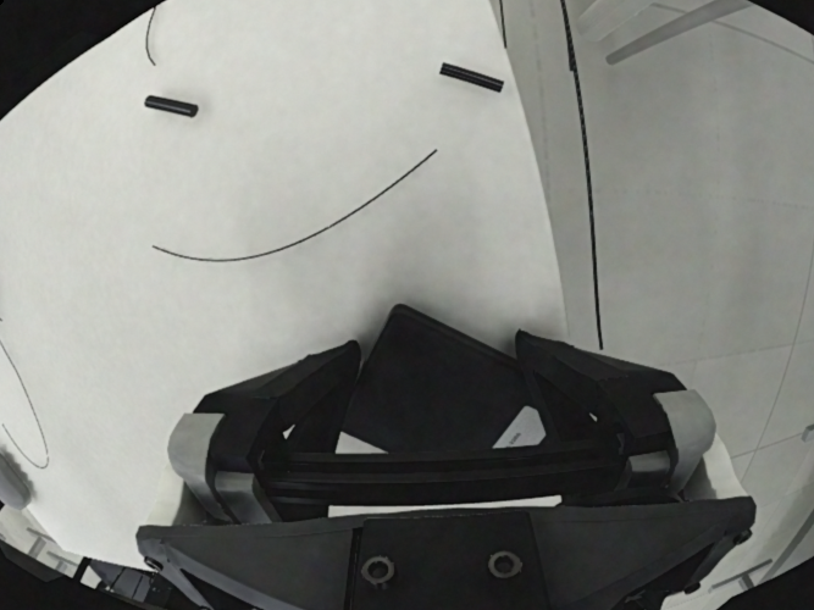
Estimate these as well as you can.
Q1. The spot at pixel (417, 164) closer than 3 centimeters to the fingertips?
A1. Nope

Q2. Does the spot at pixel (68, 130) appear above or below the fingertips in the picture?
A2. Above

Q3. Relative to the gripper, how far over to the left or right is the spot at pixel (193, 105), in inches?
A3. 4 left

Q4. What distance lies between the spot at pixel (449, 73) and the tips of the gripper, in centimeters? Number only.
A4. 11

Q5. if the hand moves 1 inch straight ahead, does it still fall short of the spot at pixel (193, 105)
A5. Nope

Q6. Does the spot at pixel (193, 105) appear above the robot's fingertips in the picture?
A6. Yep

